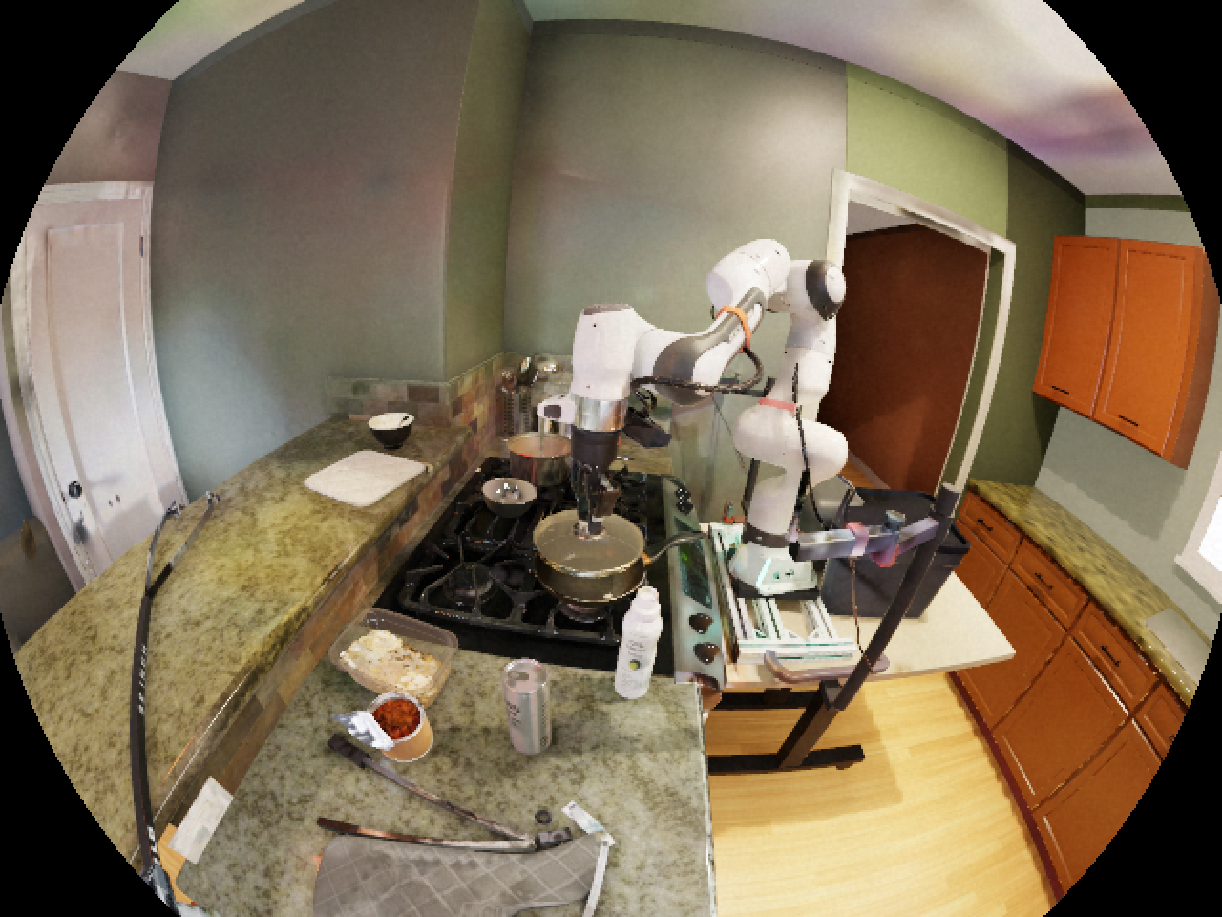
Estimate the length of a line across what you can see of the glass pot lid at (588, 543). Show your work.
Real span ≈ 18.9 cm
Edges: (533, 543), (644, 543)
Span in the image = 644 - 533 = 111 px
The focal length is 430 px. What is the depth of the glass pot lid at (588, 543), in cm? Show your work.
Distance = focal length * real span / span in the image = 430 * 18.9 / 111 = 73.2 cm
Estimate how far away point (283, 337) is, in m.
1.047
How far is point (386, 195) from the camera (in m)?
0.887
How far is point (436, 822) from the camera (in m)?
0.365
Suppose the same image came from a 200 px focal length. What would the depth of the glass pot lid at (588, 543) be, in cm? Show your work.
Distance = focal length * real span / span in the image = 200 * 18.9 / 111 = 34.1 cm
